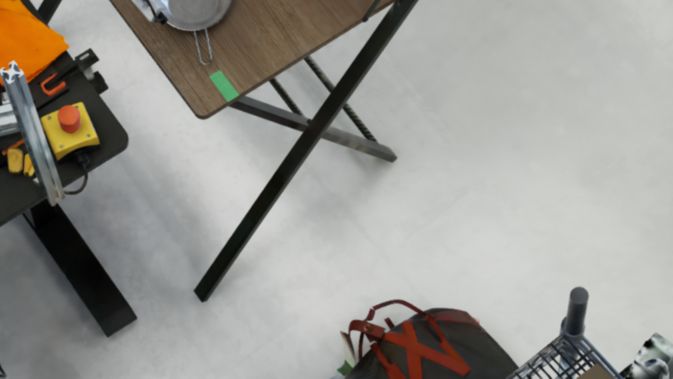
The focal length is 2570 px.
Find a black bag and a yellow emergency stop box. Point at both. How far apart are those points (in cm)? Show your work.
Black bag: pixel (398, 354), depth ≈ 480.3 cm
Yellow emergency stop box: pixel (72, 139), depth ≈ 431.8 cm
Gap in the image plane ≈ 71.2 cm
Depth gap = 480.3 − 431.8 = 48.5 cm
Total distance = √(gap in the image plane² + depth gap²) = √(71.2² + 48.5²) = 86.1 cm
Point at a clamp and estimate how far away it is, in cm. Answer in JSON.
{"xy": [53, 84], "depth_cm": 440.4}
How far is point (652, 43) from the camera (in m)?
5.28
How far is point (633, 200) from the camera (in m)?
5.11
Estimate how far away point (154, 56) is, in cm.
450.1
